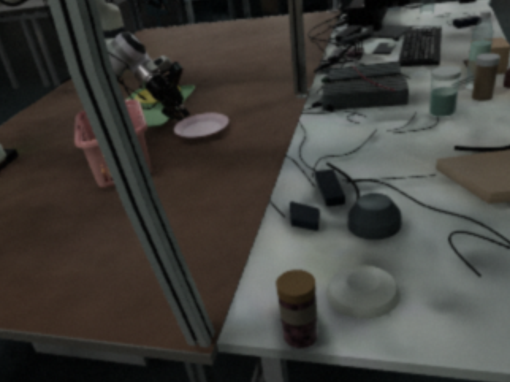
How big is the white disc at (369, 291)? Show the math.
Real size: about 13.4 cm
Endpoints: (326, 291), (400, 291)
Size in pixels = 400 - 326 = 74 px
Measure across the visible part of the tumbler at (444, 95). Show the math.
Real size: about 14.1 cm
Endpoints: (443, 117), (446, 66)
Size in pixels = sqrt((446 - 443)^2 + (117 - 66)^2) = 51 px
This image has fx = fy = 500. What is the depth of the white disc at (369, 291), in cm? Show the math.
Depth = focal length * real size / size in pixels = 500 * 13.4 / 74 = 90.5 cm
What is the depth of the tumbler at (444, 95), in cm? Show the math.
Depth = focal length * real size / size in pixels = 500 * 14.1 / 51 = 138.2 cm
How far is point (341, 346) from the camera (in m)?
0.86
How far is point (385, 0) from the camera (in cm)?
208.4
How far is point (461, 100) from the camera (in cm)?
157.2
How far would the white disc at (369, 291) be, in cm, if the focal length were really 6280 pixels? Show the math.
Depth = focal length * real size / size in pixels = 6280 * 13.4 / 74 = 1137.2 cm
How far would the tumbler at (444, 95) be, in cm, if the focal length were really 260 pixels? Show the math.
Depth = focal length * real size / size in pixels = 260 * 14.1 / 51 = 71.9 cm
